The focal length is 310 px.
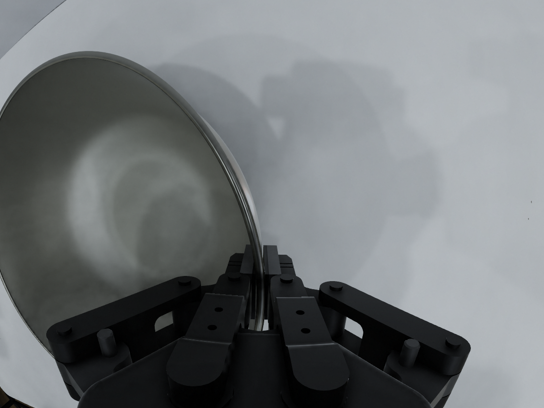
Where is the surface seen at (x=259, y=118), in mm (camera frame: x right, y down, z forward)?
(-9, -60, 212)

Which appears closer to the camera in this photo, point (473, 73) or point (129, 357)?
point (129, 357)

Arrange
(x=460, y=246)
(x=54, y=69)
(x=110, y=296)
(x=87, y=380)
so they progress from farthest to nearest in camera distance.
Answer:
1. (x=110, y=296)
2. (x=460, y=246)
3. (x=54, y=69)
4. (x=87, y=380)

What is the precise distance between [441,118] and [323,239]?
0.12 m

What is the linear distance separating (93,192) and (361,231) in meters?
0.22

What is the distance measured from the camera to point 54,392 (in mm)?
366

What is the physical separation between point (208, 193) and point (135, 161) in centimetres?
6.7

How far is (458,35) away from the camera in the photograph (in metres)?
0.17

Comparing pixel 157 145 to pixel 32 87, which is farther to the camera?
pixel 157 145

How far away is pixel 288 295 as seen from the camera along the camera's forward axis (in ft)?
0.34

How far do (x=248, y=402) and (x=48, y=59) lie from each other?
345 mm

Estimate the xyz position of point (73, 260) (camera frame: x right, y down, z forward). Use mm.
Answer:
(-172, 48, 229)

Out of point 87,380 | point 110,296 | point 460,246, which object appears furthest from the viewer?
point 110,296

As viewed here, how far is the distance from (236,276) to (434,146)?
163 millimetres

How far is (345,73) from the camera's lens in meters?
0.20

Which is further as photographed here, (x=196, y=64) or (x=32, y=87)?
(x=196, y=64)

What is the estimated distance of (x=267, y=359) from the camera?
72 millimetres

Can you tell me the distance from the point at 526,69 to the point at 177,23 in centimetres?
27.1

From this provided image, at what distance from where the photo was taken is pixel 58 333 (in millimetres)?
68

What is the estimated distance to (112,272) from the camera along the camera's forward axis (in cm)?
24.2

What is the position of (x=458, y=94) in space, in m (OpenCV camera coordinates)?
(0.130, -0.077, 0.181)

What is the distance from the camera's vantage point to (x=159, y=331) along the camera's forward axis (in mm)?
107

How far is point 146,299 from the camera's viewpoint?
94mm
